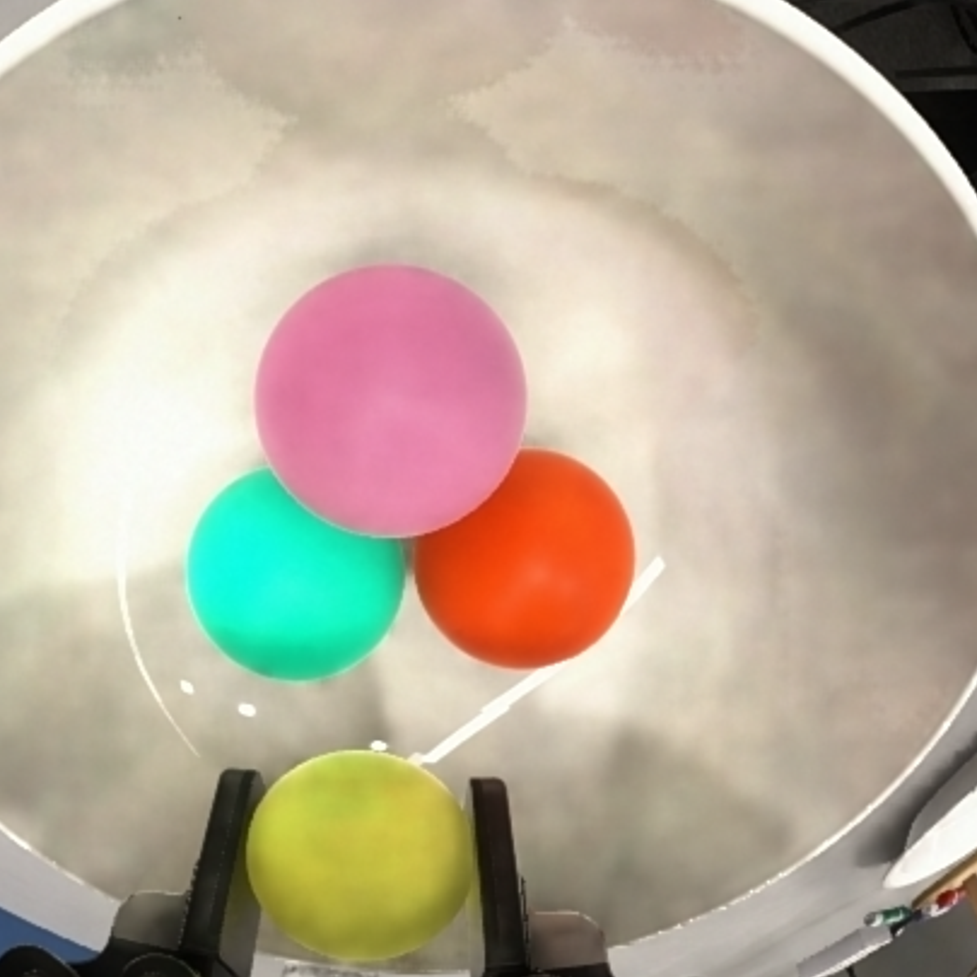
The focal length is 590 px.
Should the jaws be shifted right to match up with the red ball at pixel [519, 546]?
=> yes
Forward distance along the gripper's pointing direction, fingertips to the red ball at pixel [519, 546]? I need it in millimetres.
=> 10
